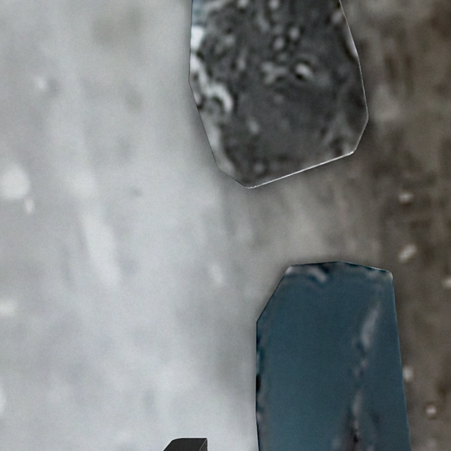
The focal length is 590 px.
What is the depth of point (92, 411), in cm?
18.0
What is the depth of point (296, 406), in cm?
17.0
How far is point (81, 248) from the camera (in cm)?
17.6
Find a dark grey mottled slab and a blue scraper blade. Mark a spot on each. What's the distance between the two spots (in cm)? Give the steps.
Dark grey mottled slab: pixel (287, 34), depth ≈ 15.2 cm
Blue scraper blade: pixel (323, 430), depth ≈ 17.0 cm
Offset across the image ≈ 10.7 cm
Depth offset = 17.0 − 15.2 = 1.8 cm
Straight-line distance = √(offset across the image² + depth offset²) = √(10.7² + 1.8²) = 10.9 cm
